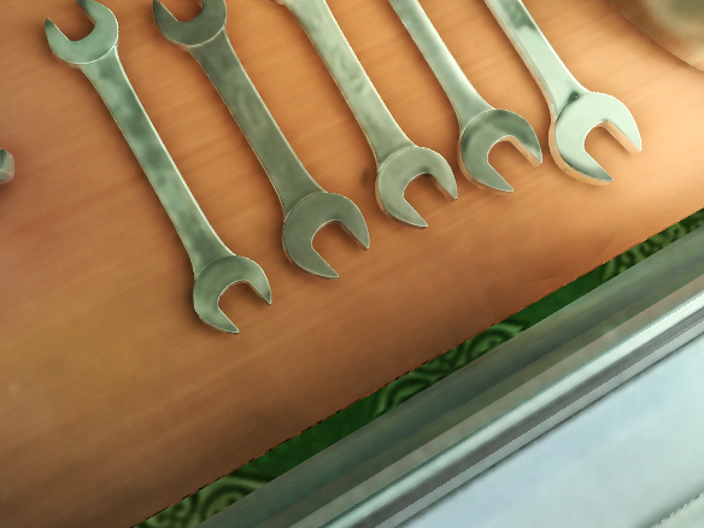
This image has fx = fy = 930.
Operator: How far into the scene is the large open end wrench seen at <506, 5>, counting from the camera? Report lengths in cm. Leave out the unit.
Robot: 40.9
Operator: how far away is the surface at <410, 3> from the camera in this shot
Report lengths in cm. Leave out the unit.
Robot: 40.1
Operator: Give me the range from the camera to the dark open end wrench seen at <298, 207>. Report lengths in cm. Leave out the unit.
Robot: 37.5
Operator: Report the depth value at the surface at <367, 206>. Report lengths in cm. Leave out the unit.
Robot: 38.7
